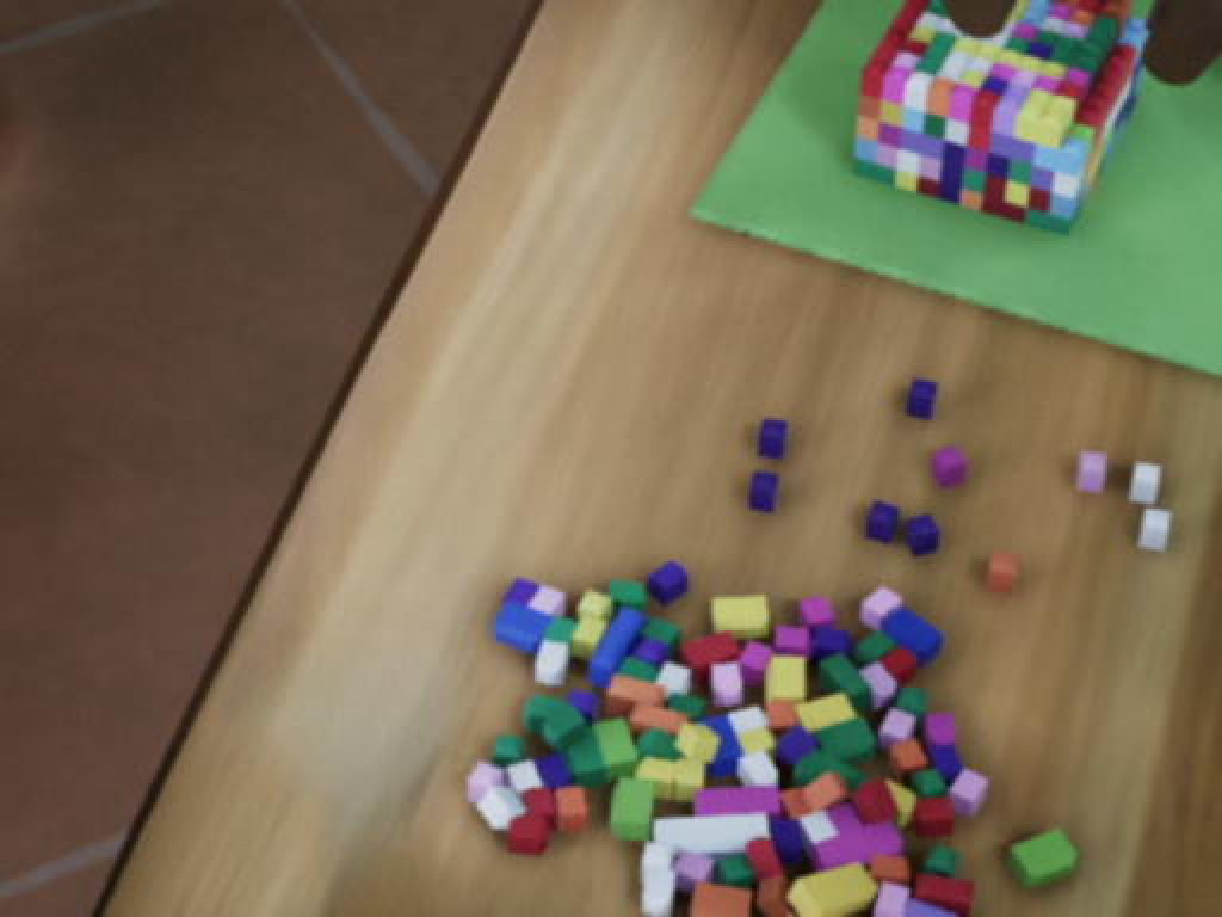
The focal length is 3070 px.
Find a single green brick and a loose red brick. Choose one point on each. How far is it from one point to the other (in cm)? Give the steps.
Single green brick: at (1048, 848), depth ≈ 87.8 cm
Loose red brick: at (932, 887), depth ≈ 86.4 cm
Offset in the image plane ≈ 3.6 cm
Depth offset = 87.8 - 86.4 = 1.4 cm
Total distance = √(offset in the image plane² + depth offset²) = √(3.6² + 1.4²) = 3.9 cm
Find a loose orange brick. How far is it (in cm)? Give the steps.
Location: (671, 719)
Edges: (627, 719), (678, 732)
Size in pixels = √((678 - 627)² + (732 - 719)²) = 53 px
True size ≈ 1.6 cm
Distance = focal length · true size / size in pixels = 3070 · 1.6 / 53 = 92.7 cm
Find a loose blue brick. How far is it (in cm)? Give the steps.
Location: (528, 636)
Edges: (495, 618), (543, 634)
Size in pixels = √((543 - 495)² + (634 - 618)²) = 51 px
True size ≈ 1.6 cm
Distance = focal length · true size / size in pixels = 3070 · 1.6 / 51 = 96.3 cm
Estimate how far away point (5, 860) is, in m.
1.473
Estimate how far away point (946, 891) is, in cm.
86.3
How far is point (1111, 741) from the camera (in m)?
0.917
